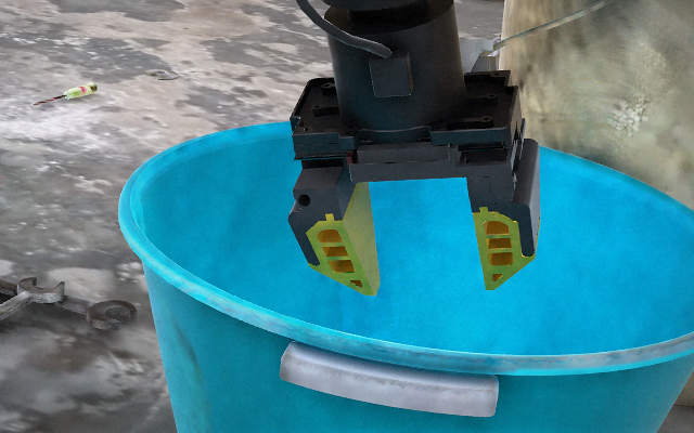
| depth difference (the dark wrench at (118, 306) farther than point (325, 181)) (mm) | 186 |
| estimated 3D distance, the dark wrench at (118, 306) to point (536, 349) (mm) | 243 |
| the long grey wrench at (27, 287) observed depth (mm) | 817 |
| point (325, 143) depth value (mm) | 618 |
| point (536, 349) camera range (mm) | 759 |
| point (282, 94) depth from viewpoint (mm) | 1288 |
| nearer to lens (point (257, 415) / point (589, 86)) | point (257, 415) |
| distance from camera to point (210, 410) (mm) | 590 |
